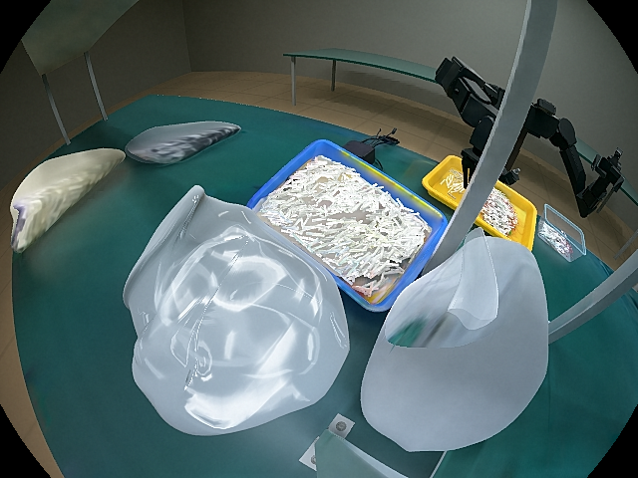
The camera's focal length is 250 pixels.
The plastic bag at pixel (218,316) and the grey post at pixel (516,102) are 16.8 inches apart.
Pixel (565,159) and the clear plastic box at pixel (570,248) are 25.5 inches apart.
Pixel (402,285) and pixel (528,272) are 7.7 inches apart.
Pixel (291,190) and pixel (441,179) are 17.2 inches apart.
Pixel (473,209) and pixel (155,128) are 42.7 inches apart.
The picture puts the plastic bag at pixel (218,316) at a depth of 11.2 inches.
Out of pixel (441,179) and pixel (291,190), the one further from the camera is pixel (441,179).
